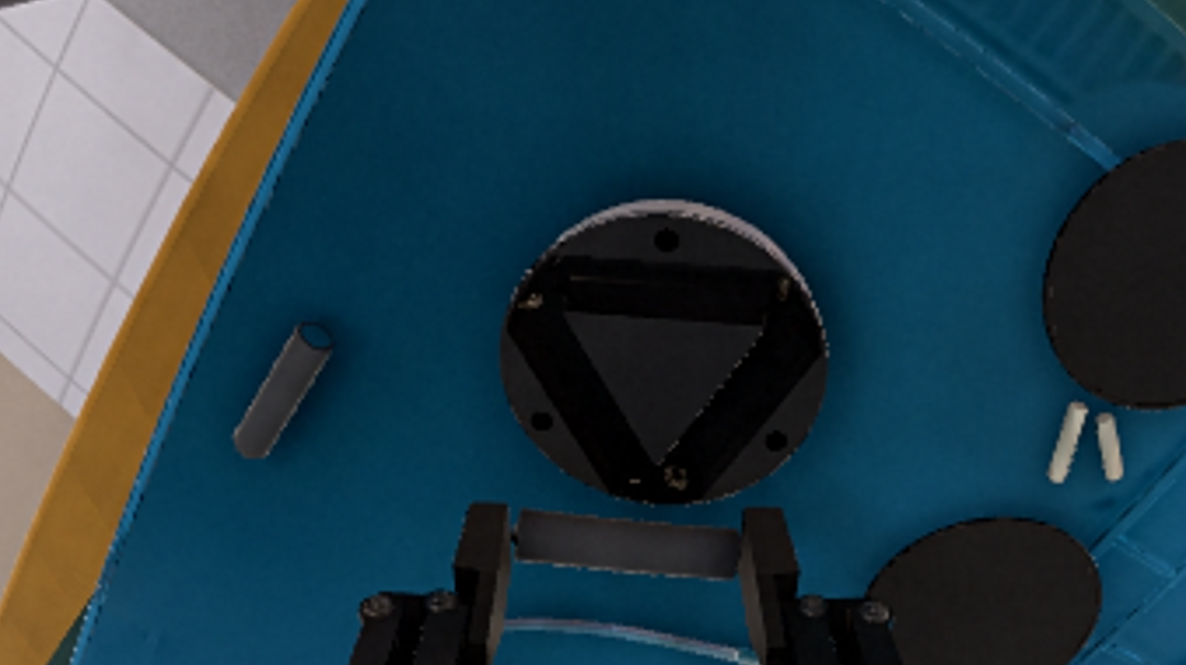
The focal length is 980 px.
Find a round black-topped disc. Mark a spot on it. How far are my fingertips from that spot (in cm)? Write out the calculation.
Where the fingertips would meet: pixel (625, 545), depth ≈ 17.8 cm
Round black-topped disc: pixel (683, 348), depth ≈ 19.0 cm
Ahead = object depth − fingertip depth = 19.0 − 17.8 = 1.2 cm
Right of the fingertips ≈ 1.2 cm
Down from the fingertips ≈ -3.6 cm
Total distance = √(ahead² + right² + down²) = √(1.2² + 1.2² + (-3.6)²) = 4.0 cm
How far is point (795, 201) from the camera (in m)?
0.202
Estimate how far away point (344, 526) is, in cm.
25.4
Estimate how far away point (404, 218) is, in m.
0.218
